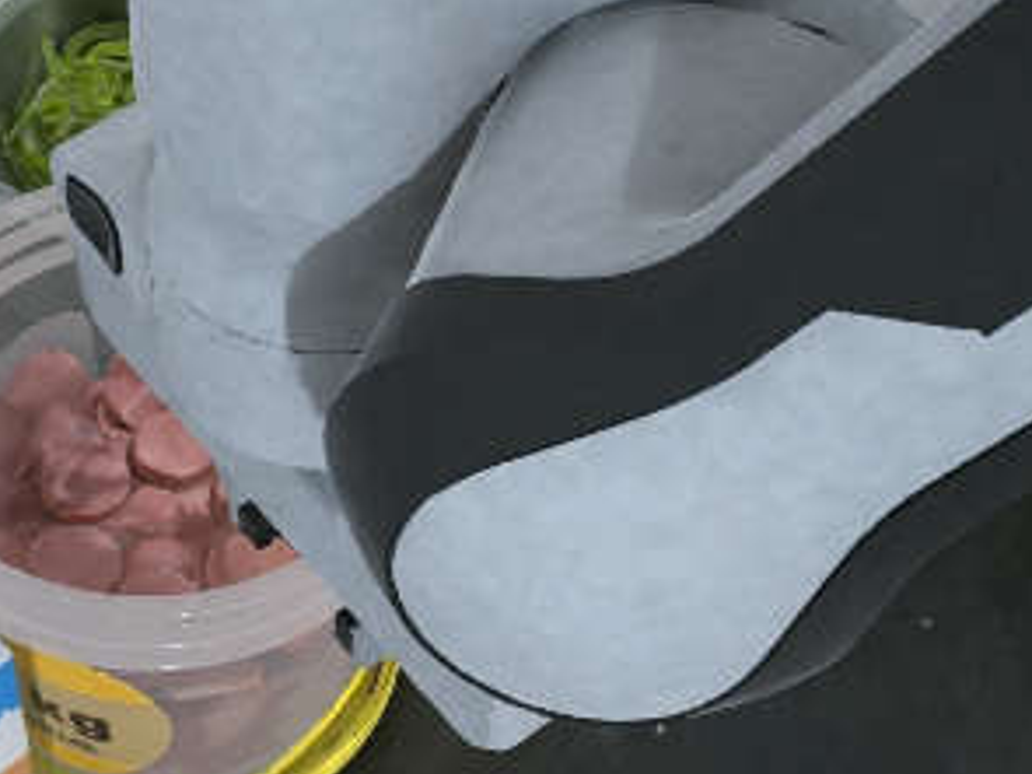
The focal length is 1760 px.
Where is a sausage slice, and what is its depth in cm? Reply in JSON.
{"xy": [64, 478], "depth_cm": 67.1}
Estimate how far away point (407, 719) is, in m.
0.699
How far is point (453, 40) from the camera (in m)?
0.339
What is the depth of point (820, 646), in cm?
30.0
